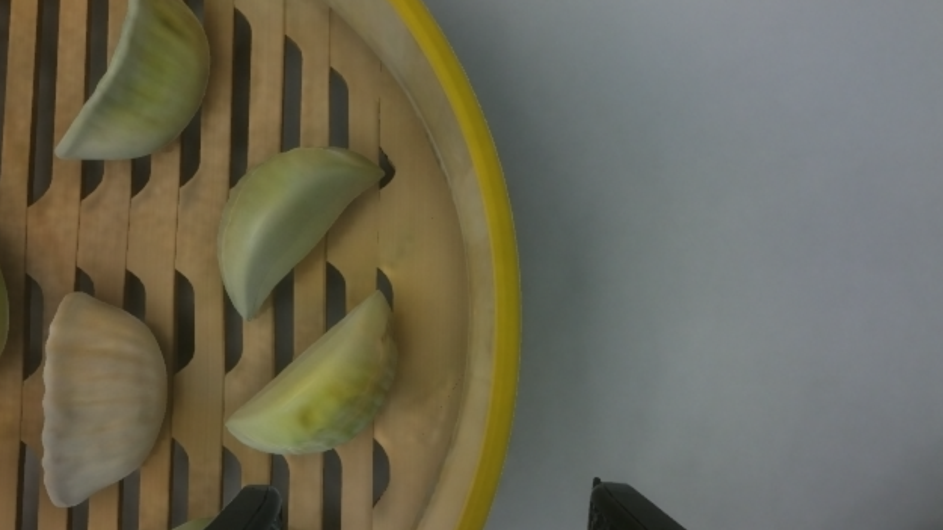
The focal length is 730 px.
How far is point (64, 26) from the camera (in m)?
0.212
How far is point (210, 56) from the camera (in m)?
0.211
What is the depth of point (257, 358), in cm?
20.5
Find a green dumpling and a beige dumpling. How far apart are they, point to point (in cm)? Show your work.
Green dumpling: at (153, 32), depth ≈ 18.7 cm
Beige dumpling: at (85, 450), depth ≈ 18.5 cm
Difference in the image plane ≈ 10.8 cm
Depth difference = 18.7 - 18.5 = 0.2 cm
Distance = √(difference in the image plane² + depth difference²) = √(10.8² + 0.2²) = 10.8 cm
